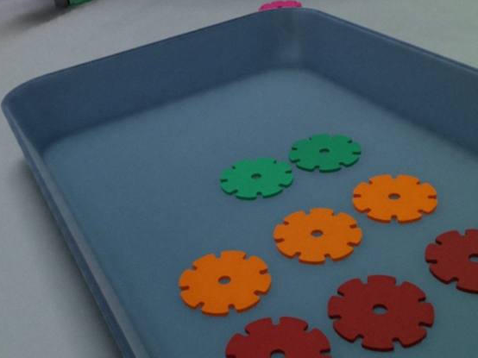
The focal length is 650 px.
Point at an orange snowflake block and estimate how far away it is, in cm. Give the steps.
Position in the image: (315, 222)
Edge pixels: (276, 244), (359, 228)
Size in pixels = sqrt((359 - 276)^2 + (244 - 228)^2) = 85 px
True size: about 3.2 cm
Distance from the camera = focal length * true size / size in pixels = 650 * 3.2 / 85 = 24.5 cm
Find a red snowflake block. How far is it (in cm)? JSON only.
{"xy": [449, 265], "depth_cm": 22.5}
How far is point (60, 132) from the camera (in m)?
0.358
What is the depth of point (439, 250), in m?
0.233
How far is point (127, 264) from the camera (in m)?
0.255
